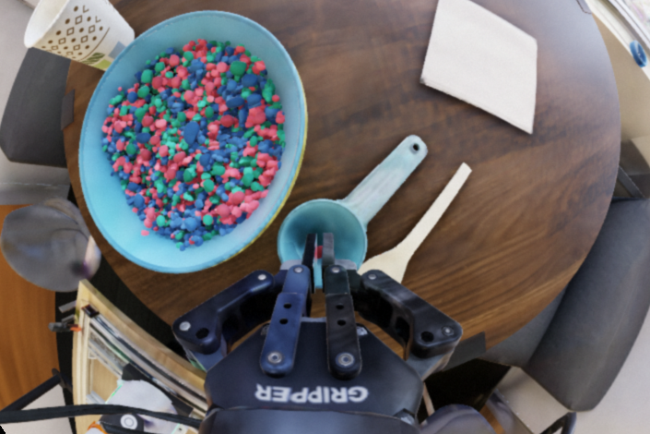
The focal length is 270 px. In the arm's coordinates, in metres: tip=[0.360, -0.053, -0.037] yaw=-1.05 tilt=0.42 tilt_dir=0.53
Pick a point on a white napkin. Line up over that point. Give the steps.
White napkin: pixel (500, 66)
Going straight down, the gripper lands at: (322, 239)
Error right in the image ~ 0.171 m
Error up in the image ~ 0.162 m
Image right, in the arm's axes = (cos(yaw), sin(yaw)) = (cos(-1.05), sin(-1.05)) = (0.498, -0.867)
Image up, in the arm's axes = (-sin(yaw), cos(yaw)) = (0.867, 0.498)
Move = error right * image right + error up * image up = 0.171 * (0.498, -0.867) + 0.162 * (0.867, 0.498) = (0.226, -0.068) m
Target = tip + move = (0.360, -0.053) + (0.226, -0.068) = (0.586, -0.121) m
Length of the move = sqrt(0.226**2 + (-0.068)**2) = 0.236 m
Lined up before moving (within 0.02 m)? 0.236 >= 0.02, so no
